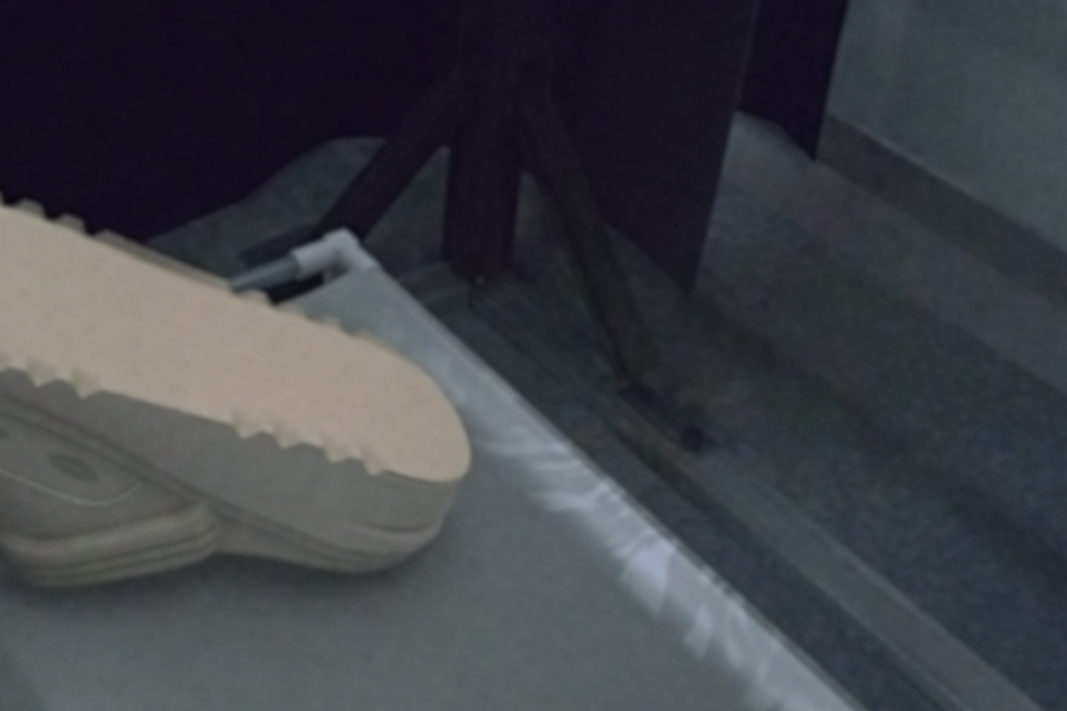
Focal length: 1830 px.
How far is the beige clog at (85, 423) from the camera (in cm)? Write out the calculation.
Actual size: about 12.9 cm
Edges: (25, 581), (151, 251)
Size in pixels = sqrt((151 - 25)^2 + (581 - 251)^2) = 353 px
Distance from the camera = focal length * actual size / size in pixels = 1830 * 12.9 / 353 = 66.9 cm
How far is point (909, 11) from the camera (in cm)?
226.3
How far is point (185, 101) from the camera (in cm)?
216.1
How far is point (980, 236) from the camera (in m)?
2.263
